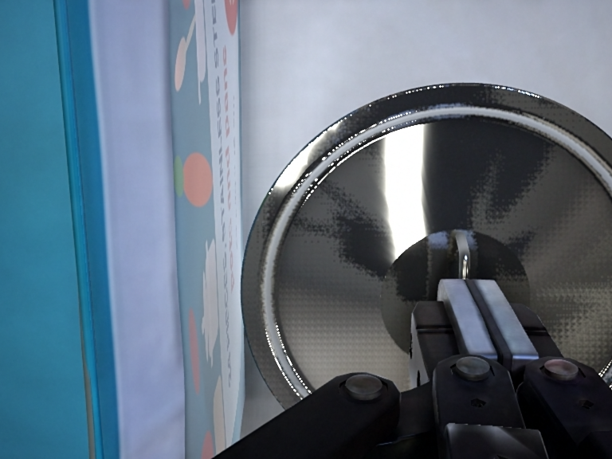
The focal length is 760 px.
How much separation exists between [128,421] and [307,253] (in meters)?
0.06

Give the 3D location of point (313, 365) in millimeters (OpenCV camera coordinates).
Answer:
(2, 33, 186)

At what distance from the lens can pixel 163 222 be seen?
0.14 metres

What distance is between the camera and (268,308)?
0.18 meters

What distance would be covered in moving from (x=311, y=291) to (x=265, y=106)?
139 millimetres

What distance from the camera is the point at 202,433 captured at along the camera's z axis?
21.6 cm

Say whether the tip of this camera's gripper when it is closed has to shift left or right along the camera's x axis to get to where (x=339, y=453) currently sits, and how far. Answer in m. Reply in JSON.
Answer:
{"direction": "left", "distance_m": 0.030}

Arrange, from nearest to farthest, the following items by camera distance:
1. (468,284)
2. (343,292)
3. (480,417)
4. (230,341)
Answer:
(480,417) → (468,284) → (343,292) → (230,341)

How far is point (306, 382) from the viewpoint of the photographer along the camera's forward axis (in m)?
0.19

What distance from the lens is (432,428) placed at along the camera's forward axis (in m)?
0.12

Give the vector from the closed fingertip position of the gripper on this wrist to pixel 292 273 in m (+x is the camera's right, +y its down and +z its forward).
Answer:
(-0.037, -0.010, 0.011)

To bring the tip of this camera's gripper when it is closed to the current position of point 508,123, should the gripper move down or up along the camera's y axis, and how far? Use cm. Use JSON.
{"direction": "up", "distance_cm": 4.3}

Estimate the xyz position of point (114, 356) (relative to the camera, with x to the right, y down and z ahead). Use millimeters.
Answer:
(-33, 22, 133)

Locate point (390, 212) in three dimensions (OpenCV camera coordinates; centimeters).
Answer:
(1.9, -0.4, 17.1)

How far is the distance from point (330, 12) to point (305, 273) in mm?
145

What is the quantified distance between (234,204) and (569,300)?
144mm

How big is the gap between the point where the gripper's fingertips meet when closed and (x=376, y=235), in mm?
26

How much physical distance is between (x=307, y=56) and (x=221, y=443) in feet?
0.48

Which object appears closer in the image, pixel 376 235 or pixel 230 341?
pixel 376 235

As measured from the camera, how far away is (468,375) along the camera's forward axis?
11.9 cm

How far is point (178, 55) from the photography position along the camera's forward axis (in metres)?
0.17

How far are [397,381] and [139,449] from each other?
0.07 meters

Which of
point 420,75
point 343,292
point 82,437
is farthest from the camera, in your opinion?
point 420,75

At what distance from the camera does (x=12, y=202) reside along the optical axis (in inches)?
4.71

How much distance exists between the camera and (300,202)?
6.86 inches

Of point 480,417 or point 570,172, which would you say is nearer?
point 480,417
